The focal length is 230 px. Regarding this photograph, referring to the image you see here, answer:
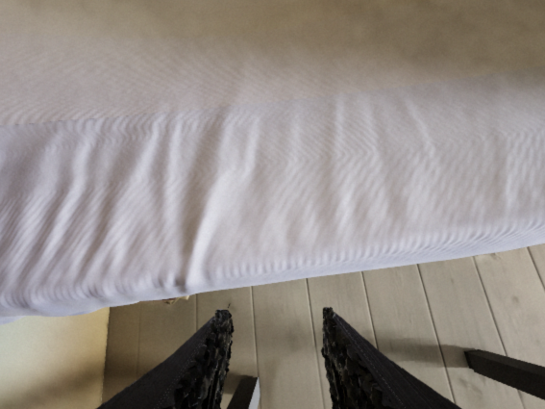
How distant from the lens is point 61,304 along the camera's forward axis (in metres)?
0.174

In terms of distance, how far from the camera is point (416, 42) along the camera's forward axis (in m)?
0.262

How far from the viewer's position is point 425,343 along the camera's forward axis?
55.6 cm

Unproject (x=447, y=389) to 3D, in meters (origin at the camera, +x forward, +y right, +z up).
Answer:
(0.515, 0.429, -0.454)

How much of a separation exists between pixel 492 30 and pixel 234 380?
2.502 ft

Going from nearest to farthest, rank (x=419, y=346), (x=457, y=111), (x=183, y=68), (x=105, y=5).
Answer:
(x=457, y=111), (x=183, y=68), (x=105, y=5), (x=419, y=346)

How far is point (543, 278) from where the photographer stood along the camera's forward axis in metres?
0.600

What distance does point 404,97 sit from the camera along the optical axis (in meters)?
0.228

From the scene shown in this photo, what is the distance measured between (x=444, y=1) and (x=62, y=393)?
0.914 metres

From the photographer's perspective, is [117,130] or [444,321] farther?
[444,321]

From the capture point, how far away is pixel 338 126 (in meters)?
0.216

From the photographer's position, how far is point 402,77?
0.789 feet

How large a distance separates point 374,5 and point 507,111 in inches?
7.64

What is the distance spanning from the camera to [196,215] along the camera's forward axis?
0.592 feet

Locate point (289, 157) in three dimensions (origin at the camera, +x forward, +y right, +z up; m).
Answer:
(0.204, 0.016, 0.037)

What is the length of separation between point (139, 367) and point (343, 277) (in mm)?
590

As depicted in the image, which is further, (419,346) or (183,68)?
(419,346)

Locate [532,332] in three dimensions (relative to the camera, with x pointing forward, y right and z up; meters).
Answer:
(0.552, 0.667, -0.331)

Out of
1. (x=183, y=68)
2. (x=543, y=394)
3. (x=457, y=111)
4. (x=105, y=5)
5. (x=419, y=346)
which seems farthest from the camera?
(x=419, y=346)

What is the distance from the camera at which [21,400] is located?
38.9 centimetres

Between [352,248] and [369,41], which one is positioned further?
[369,41]

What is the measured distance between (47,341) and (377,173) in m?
0.675

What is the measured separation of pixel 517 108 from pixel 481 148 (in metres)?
0.059
